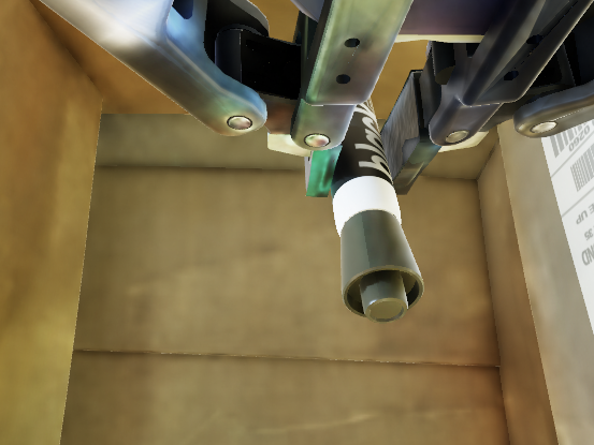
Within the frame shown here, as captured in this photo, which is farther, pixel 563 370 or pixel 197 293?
pixel 197 293

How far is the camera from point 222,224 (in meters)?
0.428

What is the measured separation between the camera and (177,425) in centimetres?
35.1

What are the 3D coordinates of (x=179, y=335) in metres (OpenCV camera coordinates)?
(-0.091, 0.088, 0.379)

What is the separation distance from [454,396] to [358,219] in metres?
0.292

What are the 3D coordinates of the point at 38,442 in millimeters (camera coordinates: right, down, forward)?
(-131, 111, 239)

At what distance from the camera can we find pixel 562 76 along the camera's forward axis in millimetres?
116

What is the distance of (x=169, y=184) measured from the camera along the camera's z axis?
0.444 metres

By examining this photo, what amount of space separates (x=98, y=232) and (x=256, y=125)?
34.1 centimetres

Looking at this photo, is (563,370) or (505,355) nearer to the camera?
(563,370)

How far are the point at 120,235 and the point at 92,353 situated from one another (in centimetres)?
10.0

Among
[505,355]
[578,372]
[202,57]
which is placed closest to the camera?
[202,57]

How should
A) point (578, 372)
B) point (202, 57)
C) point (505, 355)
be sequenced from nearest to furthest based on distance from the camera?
point (202, 57)
point (578, 372)
point (505, 355)

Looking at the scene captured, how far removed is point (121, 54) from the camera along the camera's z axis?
92mm

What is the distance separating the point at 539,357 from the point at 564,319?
0.056 metres

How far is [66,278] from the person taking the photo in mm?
285

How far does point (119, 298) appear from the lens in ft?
1.281

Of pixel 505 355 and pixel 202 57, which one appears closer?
pixel 202 57

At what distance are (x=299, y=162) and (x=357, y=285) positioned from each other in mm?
330

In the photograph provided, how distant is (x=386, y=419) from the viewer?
36.2 cm

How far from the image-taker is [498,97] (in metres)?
0.102

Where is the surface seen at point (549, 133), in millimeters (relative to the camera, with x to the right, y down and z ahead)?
(59, -20, 126)
